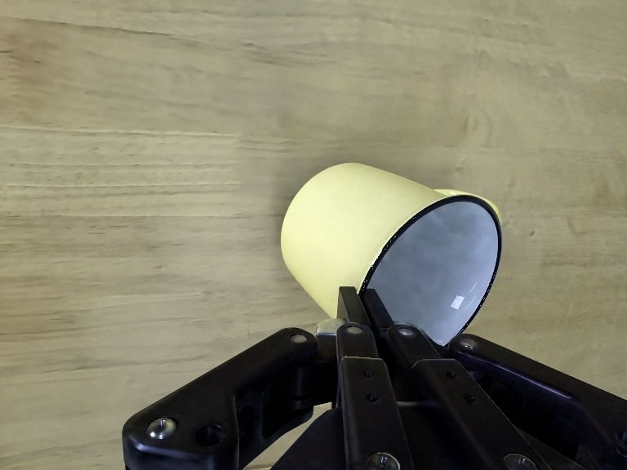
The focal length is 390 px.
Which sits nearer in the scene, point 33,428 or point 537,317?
point 33,428

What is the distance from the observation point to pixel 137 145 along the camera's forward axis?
0.742 ft

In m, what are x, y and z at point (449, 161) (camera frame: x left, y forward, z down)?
(-0.095, 0.275, -0.051)

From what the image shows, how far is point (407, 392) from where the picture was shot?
110 mm

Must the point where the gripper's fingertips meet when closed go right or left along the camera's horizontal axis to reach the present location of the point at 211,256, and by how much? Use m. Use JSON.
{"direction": "left", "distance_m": 0.084}

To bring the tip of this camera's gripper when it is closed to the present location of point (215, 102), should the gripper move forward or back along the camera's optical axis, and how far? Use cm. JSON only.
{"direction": "forward", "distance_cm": 5.7}

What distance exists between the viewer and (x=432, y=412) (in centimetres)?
9.4

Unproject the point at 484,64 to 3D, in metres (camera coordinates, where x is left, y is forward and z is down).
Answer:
(-0.114, 0.262, -0.113)

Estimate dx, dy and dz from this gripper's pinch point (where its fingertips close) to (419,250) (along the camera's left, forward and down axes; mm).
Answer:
(-48, 74, -22)

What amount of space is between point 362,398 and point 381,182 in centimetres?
12.7

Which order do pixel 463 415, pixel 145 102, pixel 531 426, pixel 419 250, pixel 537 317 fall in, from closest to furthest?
pixel 463 415 < pixel 531 426 < pixel 145 102 < pixel 419 250 < pixel 537 317

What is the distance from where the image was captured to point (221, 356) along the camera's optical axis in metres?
0.274

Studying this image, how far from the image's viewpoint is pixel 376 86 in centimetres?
24.9

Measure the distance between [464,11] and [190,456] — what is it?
280mm

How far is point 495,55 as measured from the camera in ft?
0.861

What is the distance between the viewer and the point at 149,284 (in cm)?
24.9

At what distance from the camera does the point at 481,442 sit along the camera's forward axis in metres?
0.077

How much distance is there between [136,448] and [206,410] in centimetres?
1.5

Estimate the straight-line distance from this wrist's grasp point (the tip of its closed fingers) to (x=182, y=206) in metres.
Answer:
0.129

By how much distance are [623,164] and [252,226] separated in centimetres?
29.4

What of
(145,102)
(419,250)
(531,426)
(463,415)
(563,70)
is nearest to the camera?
(463,415)

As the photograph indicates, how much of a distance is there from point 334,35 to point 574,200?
226 mm

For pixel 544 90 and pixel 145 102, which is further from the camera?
pixel 544 90

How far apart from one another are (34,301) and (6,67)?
0.428 ft

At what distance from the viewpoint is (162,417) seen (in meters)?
0.084

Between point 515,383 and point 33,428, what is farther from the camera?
point 33,428

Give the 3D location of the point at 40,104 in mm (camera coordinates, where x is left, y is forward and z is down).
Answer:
(145, 210, -70)
